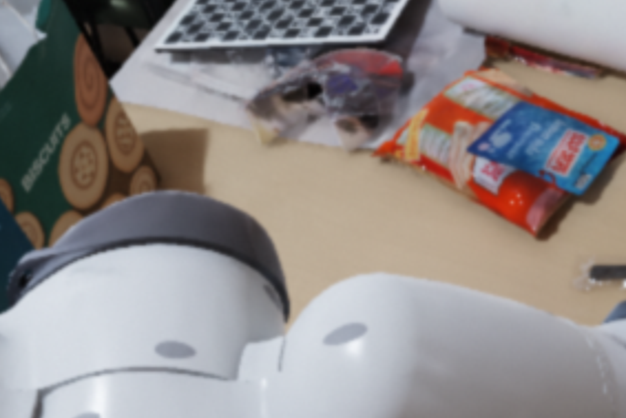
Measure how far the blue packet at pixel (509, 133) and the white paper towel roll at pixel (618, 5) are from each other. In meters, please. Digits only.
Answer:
0.16
